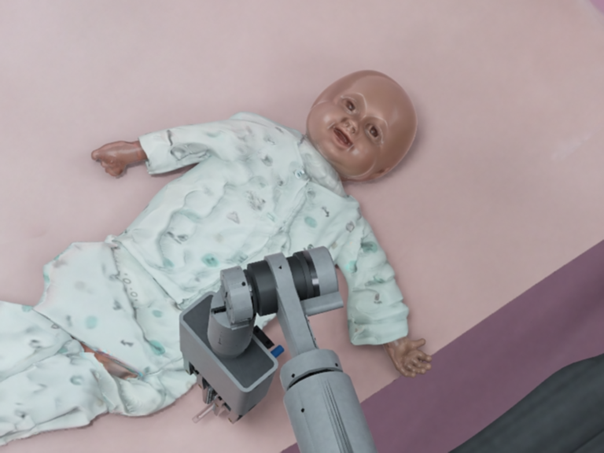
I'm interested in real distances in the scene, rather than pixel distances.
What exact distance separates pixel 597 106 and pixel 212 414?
1.998ft

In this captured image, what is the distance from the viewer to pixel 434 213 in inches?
63.62

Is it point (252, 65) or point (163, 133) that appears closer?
point (163, 133)

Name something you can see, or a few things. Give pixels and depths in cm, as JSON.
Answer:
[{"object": "baby doll", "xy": [284, 196], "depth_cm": 152.7}]

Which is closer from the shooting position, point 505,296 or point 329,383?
point 329,383

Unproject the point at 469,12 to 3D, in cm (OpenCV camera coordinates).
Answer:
(21.0, -26.9, 173.9)

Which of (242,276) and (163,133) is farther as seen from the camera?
(163,133)

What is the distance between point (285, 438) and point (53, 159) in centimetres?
42.6

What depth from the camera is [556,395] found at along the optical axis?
2.327 meters

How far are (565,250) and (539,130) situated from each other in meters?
0.159

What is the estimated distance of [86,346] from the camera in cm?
148.8

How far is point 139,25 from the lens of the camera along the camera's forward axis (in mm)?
1694

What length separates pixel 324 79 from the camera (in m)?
1.681

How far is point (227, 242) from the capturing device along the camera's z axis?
1.502 metres

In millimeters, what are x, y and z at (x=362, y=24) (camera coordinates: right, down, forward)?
(75, -250, 1719)

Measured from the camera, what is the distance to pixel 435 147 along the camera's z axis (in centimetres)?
165.3

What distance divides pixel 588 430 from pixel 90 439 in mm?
1095

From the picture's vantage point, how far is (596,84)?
5.603 feet
